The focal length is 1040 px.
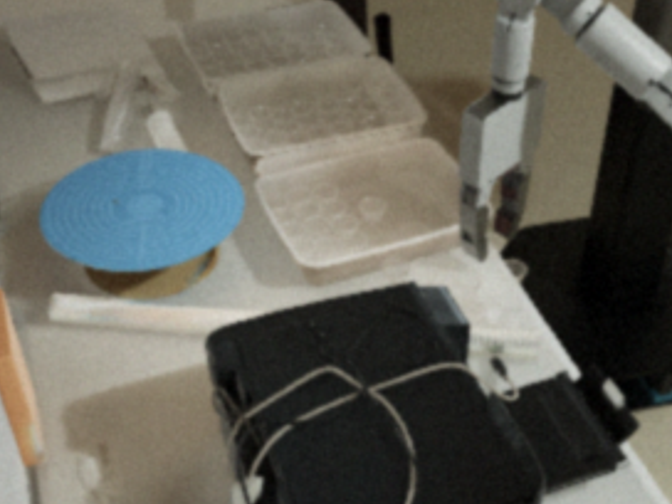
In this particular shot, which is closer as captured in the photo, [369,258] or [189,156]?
[369,258]

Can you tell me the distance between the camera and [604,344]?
2.19 meters

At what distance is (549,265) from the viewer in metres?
2.39

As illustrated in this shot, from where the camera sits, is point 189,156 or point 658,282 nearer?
point 189,156

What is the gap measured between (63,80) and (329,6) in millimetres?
565

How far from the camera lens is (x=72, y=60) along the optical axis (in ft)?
6.97

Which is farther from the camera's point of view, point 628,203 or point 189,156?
point 628,203

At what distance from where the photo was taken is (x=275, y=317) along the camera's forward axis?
4.387 ft

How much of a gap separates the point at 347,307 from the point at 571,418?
1.100 ft

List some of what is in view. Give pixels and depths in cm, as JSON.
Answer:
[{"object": "white tray", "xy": [302, 16], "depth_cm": 223.2}, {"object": "flat rectangular slab", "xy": [60, 53], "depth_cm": 214.8}, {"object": "blue disc", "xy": [166, 198], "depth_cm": 165.2}]

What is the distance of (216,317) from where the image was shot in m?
1.54

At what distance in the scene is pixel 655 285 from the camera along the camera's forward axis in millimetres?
2248

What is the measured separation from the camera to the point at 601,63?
139.6 centimetres

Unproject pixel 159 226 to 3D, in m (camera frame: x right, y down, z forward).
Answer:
(-0.264, -0.039, 1.601)

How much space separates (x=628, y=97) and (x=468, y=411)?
1.01 m

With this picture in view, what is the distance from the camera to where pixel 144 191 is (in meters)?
1.67

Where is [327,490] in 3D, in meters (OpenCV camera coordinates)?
(-0.009, 0.257, 1.123)

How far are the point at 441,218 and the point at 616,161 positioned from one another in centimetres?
51.6
